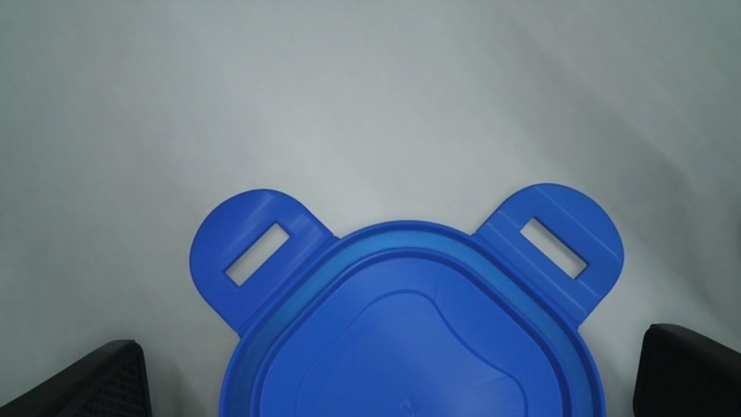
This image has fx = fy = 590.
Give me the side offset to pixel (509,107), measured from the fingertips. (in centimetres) 3.5 cm right
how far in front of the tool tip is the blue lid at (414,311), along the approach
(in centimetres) 2.5 cm
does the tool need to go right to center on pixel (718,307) Yes
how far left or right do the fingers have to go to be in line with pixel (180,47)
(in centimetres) 5.7 cm left
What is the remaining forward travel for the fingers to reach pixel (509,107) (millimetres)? 59 mm
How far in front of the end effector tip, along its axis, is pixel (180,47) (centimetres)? 7.1 cm
